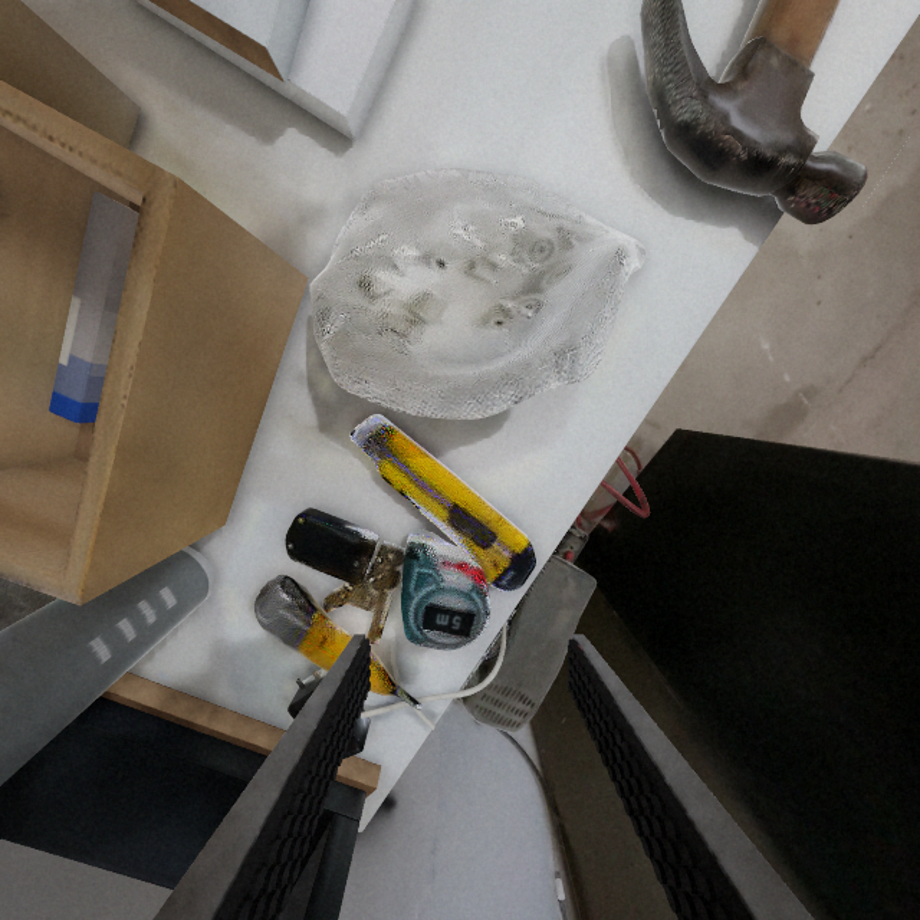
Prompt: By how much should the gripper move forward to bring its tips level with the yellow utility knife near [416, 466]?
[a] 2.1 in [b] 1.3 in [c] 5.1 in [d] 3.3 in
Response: a

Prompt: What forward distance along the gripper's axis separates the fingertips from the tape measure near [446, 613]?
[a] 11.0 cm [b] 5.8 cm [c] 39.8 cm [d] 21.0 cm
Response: b

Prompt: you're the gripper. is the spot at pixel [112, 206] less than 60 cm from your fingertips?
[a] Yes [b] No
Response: a

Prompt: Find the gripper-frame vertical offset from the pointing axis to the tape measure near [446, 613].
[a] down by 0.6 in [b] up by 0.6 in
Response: a

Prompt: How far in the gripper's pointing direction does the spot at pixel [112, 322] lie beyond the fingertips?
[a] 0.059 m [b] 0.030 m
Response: b

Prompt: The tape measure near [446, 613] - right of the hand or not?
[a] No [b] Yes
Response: a

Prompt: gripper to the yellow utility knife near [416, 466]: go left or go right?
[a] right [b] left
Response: b

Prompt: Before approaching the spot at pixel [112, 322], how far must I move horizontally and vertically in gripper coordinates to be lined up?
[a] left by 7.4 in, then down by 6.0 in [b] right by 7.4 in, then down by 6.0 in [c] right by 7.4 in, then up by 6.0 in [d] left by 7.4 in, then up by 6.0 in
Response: d

